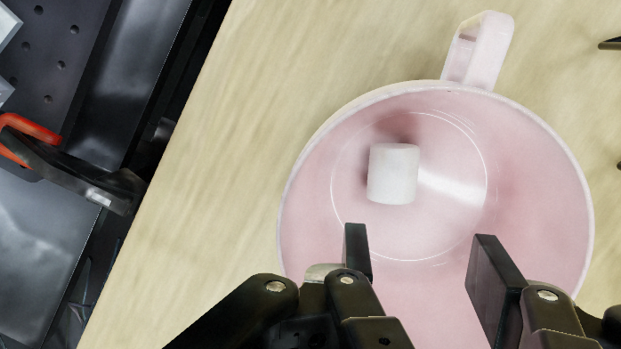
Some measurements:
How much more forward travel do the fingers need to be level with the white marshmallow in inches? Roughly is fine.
3in
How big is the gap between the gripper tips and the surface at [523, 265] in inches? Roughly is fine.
4in
